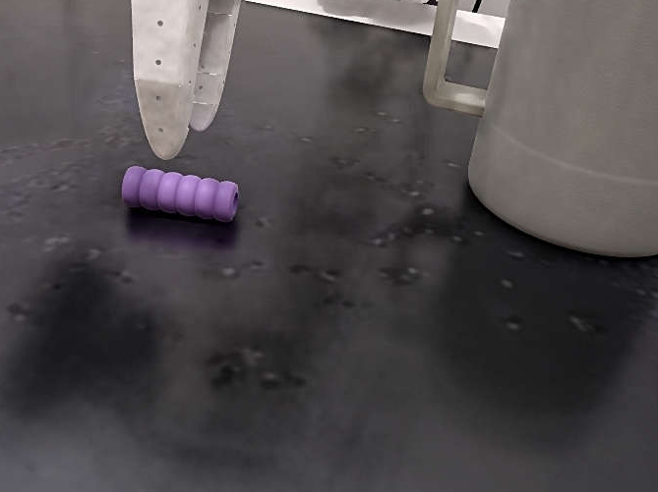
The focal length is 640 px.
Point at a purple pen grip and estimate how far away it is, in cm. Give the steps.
Pixel: (138, 188)
Edge pixels: (122, 184), (237, 203)
Apparent span = sqrt((237 - 122)**2 + (203 - 184)**2) = 117 px
Real span ~ 3.9 cm
Depth = focal length * real span / apparent span = 640 * 3.9 / 117 = 21.3 cm
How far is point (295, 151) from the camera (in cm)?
27.3
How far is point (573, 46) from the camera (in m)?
0.20
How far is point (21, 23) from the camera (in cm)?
37.4
